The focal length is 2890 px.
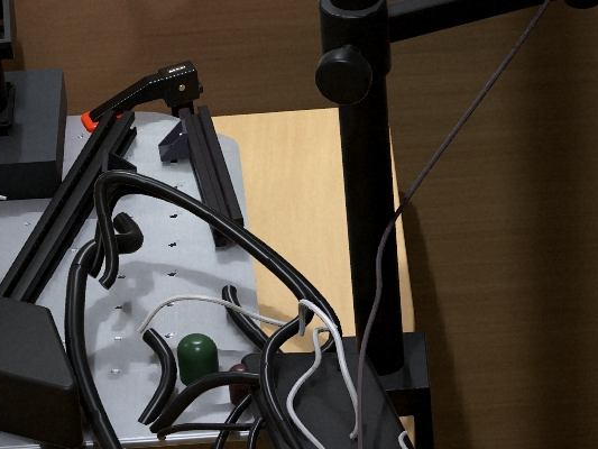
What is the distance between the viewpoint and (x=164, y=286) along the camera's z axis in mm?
2255

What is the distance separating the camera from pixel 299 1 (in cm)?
249.5

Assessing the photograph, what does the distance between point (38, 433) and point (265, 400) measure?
0.563 ft

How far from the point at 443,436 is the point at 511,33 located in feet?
1.476

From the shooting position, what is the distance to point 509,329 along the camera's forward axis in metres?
2.696

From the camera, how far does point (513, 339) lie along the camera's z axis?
8.869ft

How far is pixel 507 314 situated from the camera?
2.687 metres

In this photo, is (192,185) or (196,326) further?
(192,185)

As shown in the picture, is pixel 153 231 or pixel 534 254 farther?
pixel 534 254

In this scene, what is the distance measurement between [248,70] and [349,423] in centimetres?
55.6

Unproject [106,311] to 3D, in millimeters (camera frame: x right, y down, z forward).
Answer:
(-149, 67, 2234)

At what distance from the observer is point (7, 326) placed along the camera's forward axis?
2.131 m

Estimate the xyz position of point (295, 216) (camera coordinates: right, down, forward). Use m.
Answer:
(-0.003, -0.007, 2.341)

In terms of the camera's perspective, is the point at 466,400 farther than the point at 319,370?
Yes

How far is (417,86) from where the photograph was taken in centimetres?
254.2

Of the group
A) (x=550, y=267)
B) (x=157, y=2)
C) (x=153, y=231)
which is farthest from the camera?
(x=550, y=267)

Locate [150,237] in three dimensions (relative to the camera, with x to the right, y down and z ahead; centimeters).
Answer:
(-11.8, 1.0, 231.3)

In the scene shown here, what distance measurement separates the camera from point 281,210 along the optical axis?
2349 mm

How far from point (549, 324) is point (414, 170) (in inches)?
8.57

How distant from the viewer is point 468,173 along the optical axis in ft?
8.514

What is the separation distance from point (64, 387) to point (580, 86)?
67.5 cm

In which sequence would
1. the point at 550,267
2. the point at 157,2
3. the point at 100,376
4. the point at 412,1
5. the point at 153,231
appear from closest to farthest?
the point at 412,1 → the point at 100,376 → the point at 153,231 → the point at 157,2 → the point at 550,267

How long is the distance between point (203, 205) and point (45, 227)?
7.48 inches
